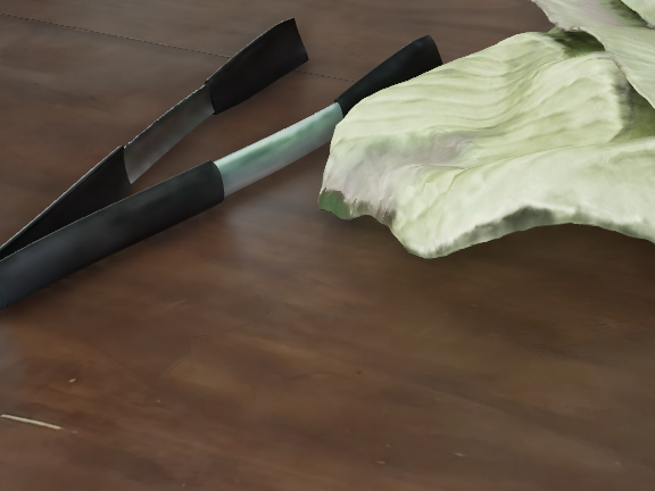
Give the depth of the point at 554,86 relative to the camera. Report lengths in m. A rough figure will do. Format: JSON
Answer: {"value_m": 1.5}
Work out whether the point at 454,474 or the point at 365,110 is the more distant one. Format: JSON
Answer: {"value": "point at 365,110"}
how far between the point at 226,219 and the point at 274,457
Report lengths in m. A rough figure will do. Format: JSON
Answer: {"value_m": 0.2}
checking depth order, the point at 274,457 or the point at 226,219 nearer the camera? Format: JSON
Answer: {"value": "point at 274,457"}
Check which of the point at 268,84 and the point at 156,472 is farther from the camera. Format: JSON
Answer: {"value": "point at 268,84"}
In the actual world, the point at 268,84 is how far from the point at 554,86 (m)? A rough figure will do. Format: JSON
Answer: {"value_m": 0.2}
